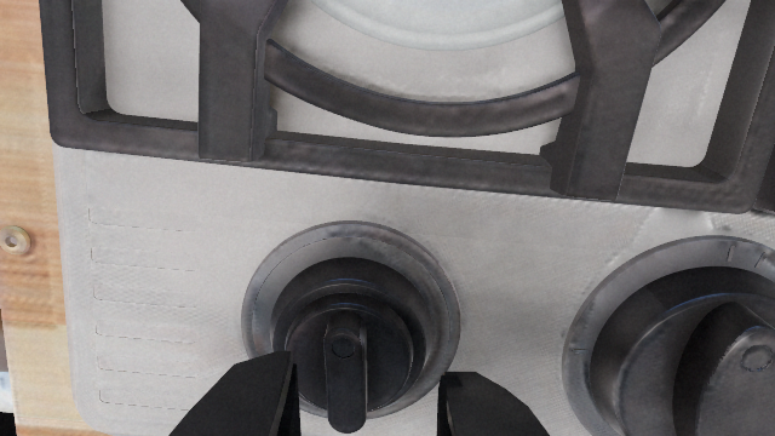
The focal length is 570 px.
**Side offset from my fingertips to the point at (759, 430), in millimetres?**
Right by 76 mm.

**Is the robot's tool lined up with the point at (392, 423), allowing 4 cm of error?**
Yep.

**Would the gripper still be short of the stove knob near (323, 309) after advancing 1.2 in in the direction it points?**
Nope.

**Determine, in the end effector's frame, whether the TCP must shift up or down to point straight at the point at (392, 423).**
Down.

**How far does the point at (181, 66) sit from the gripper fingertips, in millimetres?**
74 mm.

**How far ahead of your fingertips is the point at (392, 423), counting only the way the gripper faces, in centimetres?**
3.2 cm.

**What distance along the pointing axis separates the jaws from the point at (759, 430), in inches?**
0.4 in.

